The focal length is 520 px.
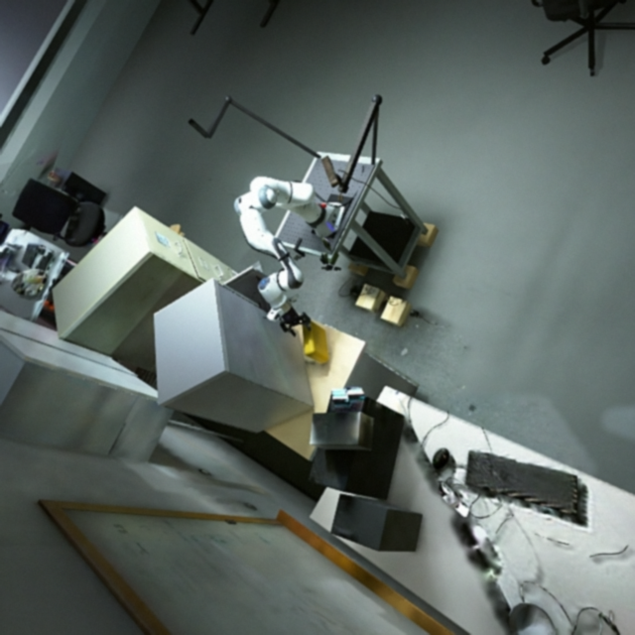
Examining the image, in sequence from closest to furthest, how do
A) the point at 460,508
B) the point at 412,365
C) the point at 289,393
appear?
the point at 460,508
the point at 289,393
the point at 412,365

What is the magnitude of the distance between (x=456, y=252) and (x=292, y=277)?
155.9 centimetres

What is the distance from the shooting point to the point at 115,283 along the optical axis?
8.401 feet

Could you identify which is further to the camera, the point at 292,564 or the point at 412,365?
the point at 412,365

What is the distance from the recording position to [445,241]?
11.728 ft

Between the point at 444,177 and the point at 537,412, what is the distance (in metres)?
1.830

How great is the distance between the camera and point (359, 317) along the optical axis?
12.253 feet

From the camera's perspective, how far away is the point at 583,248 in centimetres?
305.1

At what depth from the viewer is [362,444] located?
2.016m

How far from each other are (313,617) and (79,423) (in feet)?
3.947

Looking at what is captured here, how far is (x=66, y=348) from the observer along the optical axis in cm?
245.8

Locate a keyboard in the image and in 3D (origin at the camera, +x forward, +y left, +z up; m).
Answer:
(482,476), at (2.192, -0.702, -0.677)

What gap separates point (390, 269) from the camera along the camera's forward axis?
3.531 metres

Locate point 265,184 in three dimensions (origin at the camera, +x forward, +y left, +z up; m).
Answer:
(2.453, 0.248, 0.635)

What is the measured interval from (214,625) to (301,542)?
1034 mm

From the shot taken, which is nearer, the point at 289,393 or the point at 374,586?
the point at 374,586

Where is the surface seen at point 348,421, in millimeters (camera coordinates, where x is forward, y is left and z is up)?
(2046, -124, -411)

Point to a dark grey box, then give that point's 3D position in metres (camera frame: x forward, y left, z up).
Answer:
[372, 518], at (2.015, -0.215, -0.785)

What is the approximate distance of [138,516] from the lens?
5.706 ft
